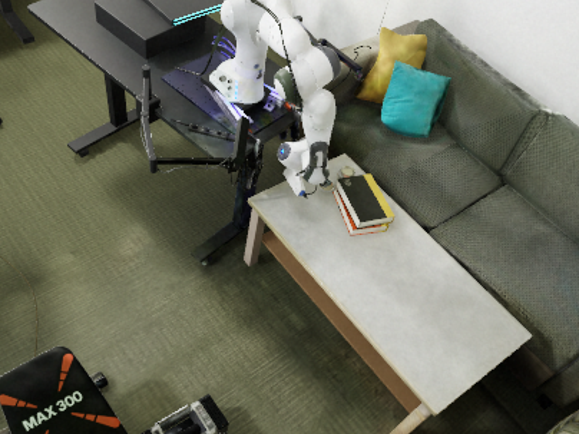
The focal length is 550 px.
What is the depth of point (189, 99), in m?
2.15
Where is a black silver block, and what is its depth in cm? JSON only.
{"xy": [204, 418], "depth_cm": 204.3}
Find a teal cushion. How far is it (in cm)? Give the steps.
Location: (407, 103)
Opposite edges: (402, 135), (423, 70)
Apparent size = √((423 - 402)² + (135 - 70)²) = 68 px
Physical size ≈ 31.0 cm
Distance = focal length × physical size / apparent size = 550 × 31.0 / 68 = 250.7 cm
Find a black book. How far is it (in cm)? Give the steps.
Location: (354, 189)
Opposite edges: (347, 209), (381, 192)
Apparent size = √((381 - 347)² + (209 - 192)²) = 38 px
Physical size ≈ 16.4 cm
Distance = focal length × physical size / apparent size = 550 × 16.4 / 38 = 237.4 cm
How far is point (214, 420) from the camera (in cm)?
204.4
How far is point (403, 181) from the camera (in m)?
2.54
